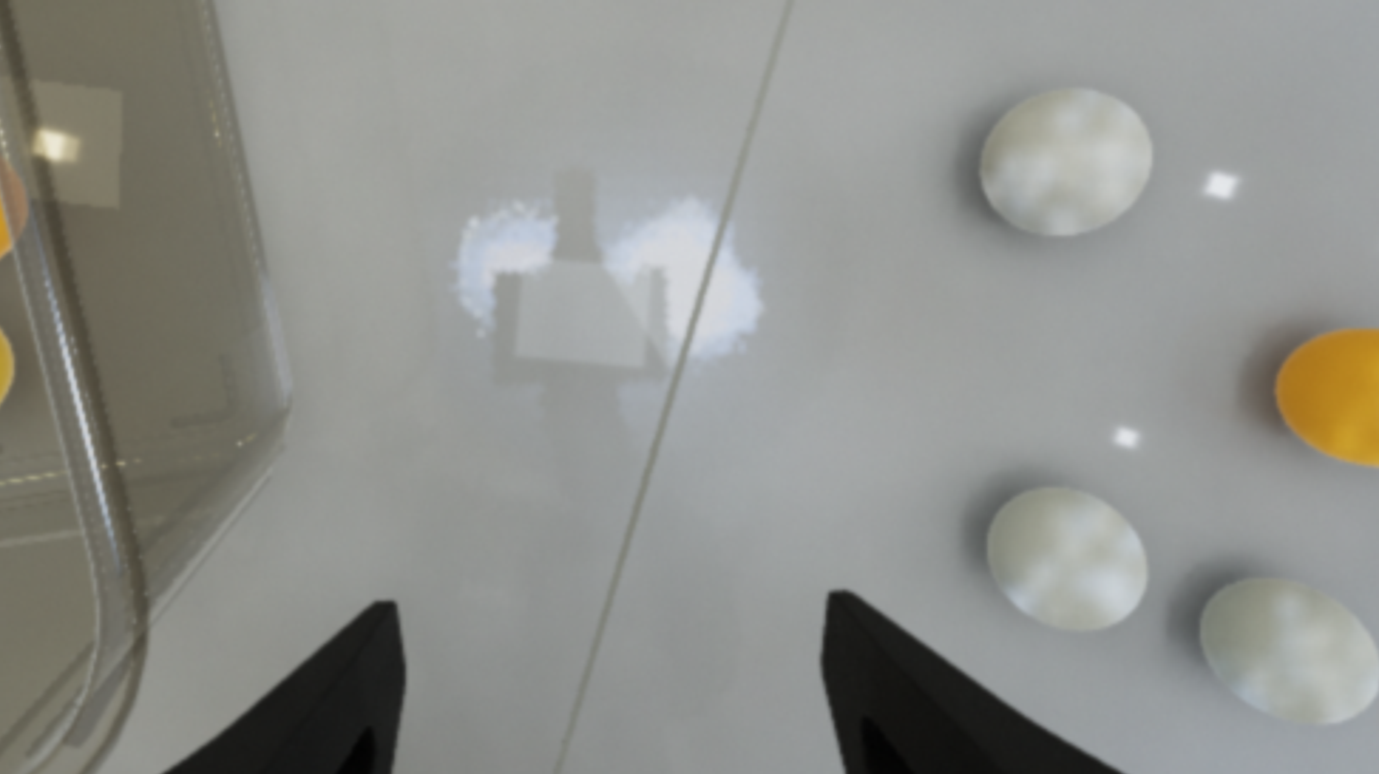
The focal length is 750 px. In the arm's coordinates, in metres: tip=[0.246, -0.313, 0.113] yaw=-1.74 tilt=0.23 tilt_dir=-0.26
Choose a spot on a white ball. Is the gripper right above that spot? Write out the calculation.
White ball: pixel (1045, 537)
Where the gripper would land: (590, 386)
Error right in the image: about 0.129 m
Error up in the image: about -0.041 m
Image right, in the arm's axes = (cos(yaw), sin(yaw)) = (cos(-1.74), sin(-1.74)) = (-0.168, -0.986)
Image up, in the arm's axes = (-sin(yaw), cos(yaw)) = (0.986, -0.168)
Move = error right * image right + error up * image up = 0.129 * (-0.168, -0.986) + (-0.041) * (0.986, -0.168) = (-0.062, -0.120) m
Goal = tip + move = (0.246, -0.313) + (-0.062, -0.120) = (0.184, -0.433) m
Length of the move = sqrt((-0.062)^2 + (-0.120)^2) = 0.135 m
Lined up (within 0.02 m)? 0.135 >= 0.02, so no
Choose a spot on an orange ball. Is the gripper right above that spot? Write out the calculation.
Orange ball: pixel (1349, 389)
Where the gripper would land: (590, 386)
Error right in the image: about 0.213 m
Error up in the image: about -0.001 m
Image right, in the arm's axes = (cos(yaw), sin(yaw)) = (cos(-1.74), sin(-1.74)) = (-0.168, -0.986)
Image up, in the arm's axes = (-sin(yaw), cos(yaw)) = (0.986, -0.168)
Move = error right * image right + error up * image up = 0.213 * (-0.168, -0.986) + (-0.001) * (0.986, -0.168) = (-0.037, -0.210) m
Goal = tip + move = (0.246, -0.313) + (-0.037, -0.210) = (0.209, -0.523) m
Length of the move = sqrt((-0.037)^2 + (-0.210)^2) = 0.213 m
Lined up (within 0.02 m)? 0.213 >= 0.02, so no
